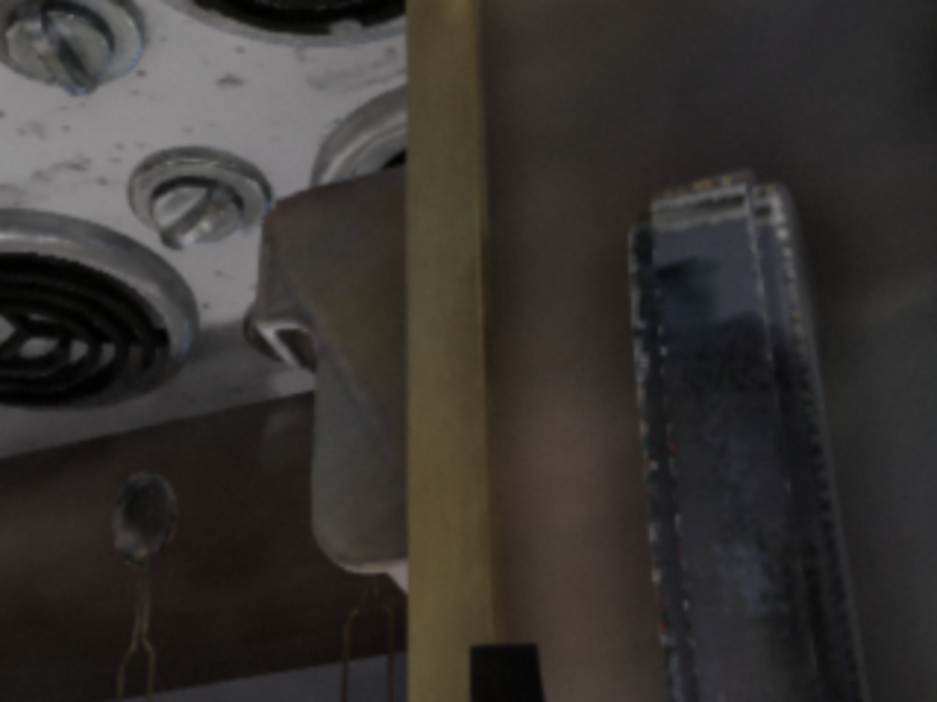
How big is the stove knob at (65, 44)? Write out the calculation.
Actual size ≈ 3.5 cm
Edge pixels: (9, 16), (108, 66)
Size in pixels = √((108 - 9)² + (66 - 16)²) = 111 px
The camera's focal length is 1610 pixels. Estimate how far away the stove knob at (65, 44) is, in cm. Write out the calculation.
Depth = focal length · actual size / size in pixels = 1610 · 3.5 / 111 = 50.8 cm
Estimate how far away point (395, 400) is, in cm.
24.7
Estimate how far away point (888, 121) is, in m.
0.23
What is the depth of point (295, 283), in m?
0.27
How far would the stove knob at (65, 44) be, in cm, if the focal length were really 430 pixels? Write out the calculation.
Depth = focal length · actual size / size in pixels = 430 · 3.5 / 111 = 13.6 cm
